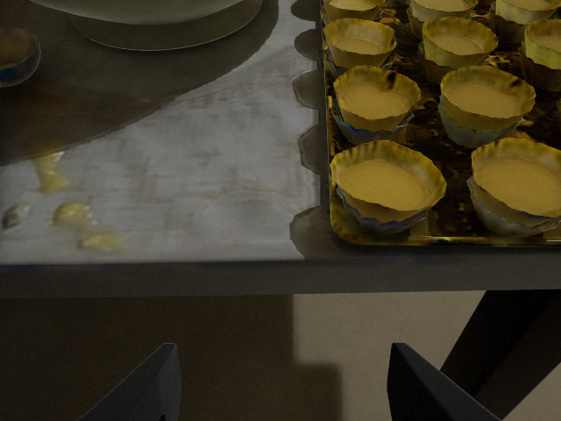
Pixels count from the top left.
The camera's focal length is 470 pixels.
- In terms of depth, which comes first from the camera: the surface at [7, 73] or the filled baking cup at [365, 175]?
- the filled baking cup at [365, 175]
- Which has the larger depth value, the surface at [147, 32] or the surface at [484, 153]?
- the surface at [147, 32]
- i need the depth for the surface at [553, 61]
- 9.7 in
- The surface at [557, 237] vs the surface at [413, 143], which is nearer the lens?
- the surface at [557, 237]
